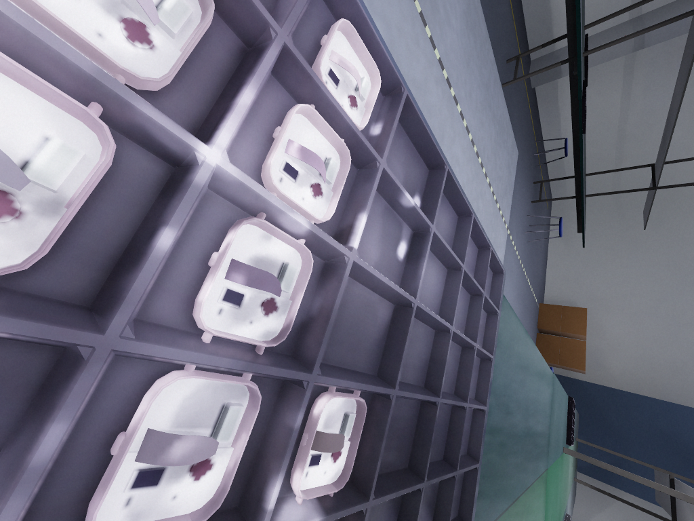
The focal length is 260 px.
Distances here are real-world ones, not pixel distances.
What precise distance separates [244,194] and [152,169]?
0.027 meters

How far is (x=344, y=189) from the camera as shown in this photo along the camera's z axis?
0.478ft

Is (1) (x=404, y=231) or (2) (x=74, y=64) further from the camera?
(1) (x=404, y=231)

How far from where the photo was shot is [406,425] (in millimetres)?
200

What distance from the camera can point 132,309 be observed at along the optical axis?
0.069 metres

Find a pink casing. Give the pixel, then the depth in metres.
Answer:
(270, 271), 0.111 metres

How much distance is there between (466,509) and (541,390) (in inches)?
27.91

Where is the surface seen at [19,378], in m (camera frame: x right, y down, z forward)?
(-0.079, 0.029, 0.064)

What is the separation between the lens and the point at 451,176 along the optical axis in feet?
0.735

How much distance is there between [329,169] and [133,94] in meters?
0.079

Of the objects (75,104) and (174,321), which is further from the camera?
(174,321)

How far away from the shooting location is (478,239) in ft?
0.984

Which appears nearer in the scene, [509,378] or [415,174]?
[415,174]

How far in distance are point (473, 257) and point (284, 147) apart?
263 millimetres

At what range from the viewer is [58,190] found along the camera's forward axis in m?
0.066

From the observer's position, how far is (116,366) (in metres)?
0.077

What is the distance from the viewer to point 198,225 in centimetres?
9.2

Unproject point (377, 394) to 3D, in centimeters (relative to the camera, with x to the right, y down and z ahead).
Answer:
(1.9, 8.5, 16.6)
